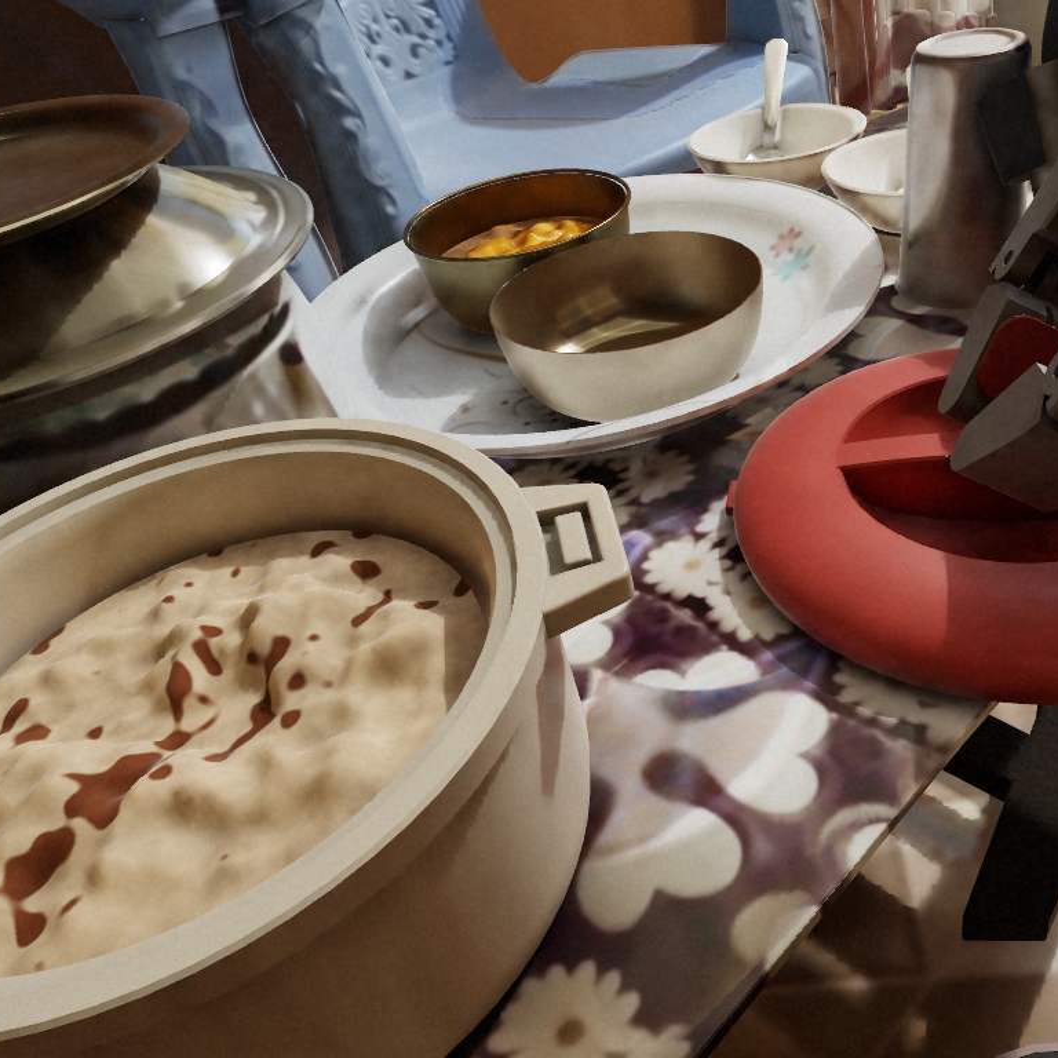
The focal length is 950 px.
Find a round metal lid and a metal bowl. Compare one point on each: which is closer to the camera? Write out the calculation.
Round metal lid: pixel (43, 164), depth ≈ 33.8 cm
Metal bowl: pixel (638, 299), depth ≈ 48.7 cm
Depths: 33.8 < 48.7
Closer to the camera: round metal lid
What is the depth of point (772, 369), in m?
0.382
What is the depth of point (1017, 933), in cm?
52.9
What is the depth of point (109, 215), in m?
0.313
